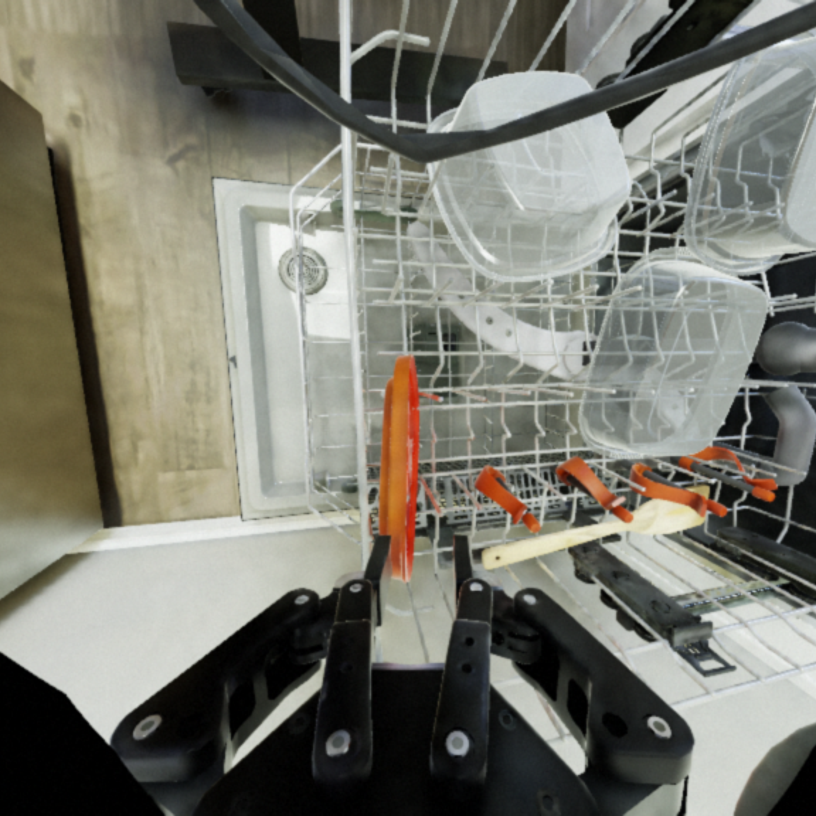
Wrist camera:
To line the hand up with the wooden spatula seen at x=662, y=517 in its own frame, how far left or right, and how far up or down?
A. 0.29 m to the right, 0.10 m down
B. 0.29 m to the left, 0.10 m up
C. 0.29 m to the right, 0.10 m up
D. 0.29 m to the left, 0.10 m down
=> A
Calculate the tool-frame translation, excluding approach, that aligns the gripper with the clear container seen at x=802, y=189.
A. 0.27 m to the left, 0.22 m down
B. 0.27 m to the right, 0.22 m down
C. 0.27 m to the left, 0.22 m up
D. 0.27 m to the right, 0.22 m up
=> D
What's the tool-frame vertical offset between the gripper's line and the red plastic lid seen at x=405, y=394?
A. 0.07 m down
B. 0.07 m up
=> B
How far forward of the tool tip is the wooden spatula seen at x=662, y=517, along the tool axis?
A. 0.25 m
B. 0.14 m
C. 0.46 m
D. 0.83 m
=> A
